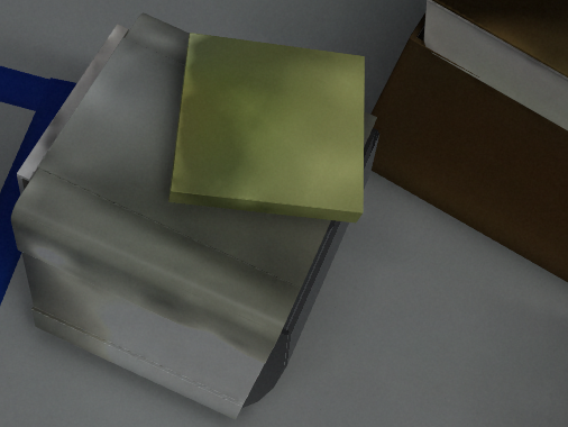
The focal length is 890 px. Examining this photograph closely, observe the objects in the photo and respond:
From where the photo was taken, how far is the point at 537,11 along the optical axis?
430 mm

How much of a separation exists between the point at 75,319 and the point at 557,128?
0.249 metres

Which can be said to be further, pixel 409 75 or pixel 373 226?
pixel 373 226

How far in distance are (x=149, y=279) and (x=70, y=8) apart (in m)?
0.274

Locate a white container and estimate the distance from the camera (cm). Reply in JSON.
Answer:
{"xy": [210, 267], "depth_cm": 34.4}

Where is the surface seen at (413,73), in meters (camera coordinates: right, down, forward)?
(0.066, -0.071, 0.453)

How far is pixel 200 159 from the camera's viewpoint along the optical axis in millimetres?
351

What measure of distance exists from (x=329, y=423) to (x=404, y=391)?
0.151 ft

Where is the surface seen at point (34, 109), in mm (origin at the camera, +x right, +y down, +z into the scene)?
(-145, -60, 519)

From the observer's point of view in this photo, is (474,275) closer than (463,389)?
No

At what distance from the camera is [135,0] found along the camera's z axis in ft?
1.858

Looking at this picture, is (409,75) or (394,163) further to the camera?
(394,163)

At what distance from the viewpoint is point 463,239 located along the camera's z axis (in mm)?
530

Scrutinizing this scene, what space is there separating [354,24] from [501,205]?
0.544 ft

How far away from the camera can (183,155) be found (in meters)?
0.350

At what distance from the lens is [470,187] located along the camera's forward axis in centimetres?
50.4

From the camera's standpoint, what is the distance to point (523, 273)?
0.527 meters

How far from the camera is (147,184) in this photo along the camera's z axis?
353 millimetres
